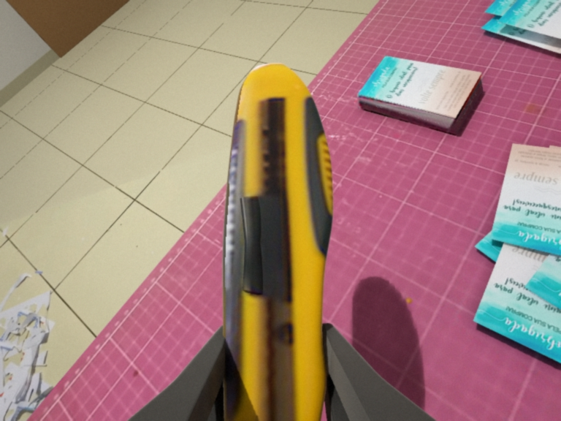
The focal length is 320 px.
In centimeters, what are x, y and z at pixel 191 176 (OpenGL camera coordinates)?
(-38.2, 14.6, -138.9)

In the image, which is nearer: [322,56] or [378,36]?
[378,36]

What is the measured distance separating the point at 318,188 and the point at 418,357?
13.5 centimetres

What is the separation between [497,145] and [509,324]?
0.429ft

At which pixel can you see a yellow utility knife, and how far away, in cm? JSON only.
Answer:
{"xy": [276, 199], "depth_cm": 10.6}

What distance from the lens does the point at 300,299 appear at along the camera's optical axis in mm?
94

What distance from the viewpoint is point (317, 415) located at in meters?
0.085

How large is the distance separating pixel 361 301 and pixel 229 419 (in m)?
0.139

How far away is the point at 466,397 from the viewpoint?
0.554 feet

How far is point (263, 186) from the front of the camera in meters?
0.107

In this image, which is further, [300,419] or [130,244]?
[130,244]

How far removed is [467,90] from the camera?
0.247 m

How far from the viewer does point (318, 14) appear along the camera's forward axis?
173.9 cm

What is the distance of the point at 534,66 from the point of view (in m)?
0.261

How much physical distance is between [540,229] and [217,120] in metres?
1.479

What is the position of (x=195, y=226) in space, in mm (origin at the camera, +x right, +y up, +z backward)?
(-72, -13, -273)

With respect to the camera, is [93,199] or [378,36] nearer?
[378,36]

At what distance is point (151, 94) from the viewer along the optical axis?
1785 millimetres
